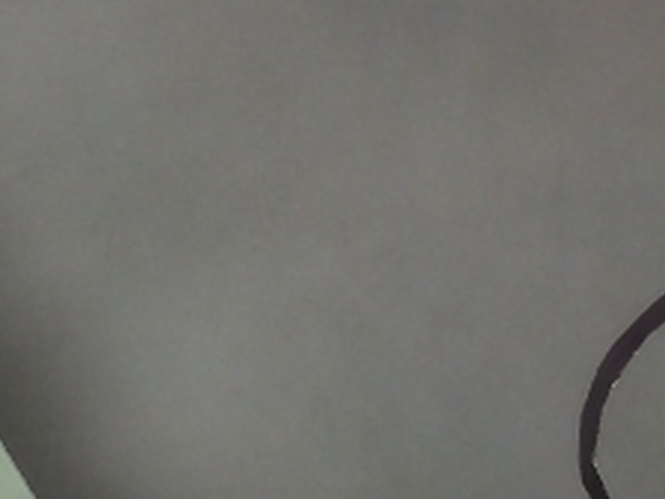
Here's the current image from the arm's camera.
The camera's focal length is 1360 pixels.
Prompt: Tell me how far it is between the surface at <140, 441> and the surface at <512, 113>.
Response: 26.3 centimetres

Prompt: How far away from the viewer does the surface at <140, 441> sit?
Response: 73.1 centimetres

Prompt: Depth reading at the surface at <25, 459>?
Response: 73.3 centimetres

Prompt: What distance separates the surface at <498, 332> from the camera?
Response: 72.1 centimetres

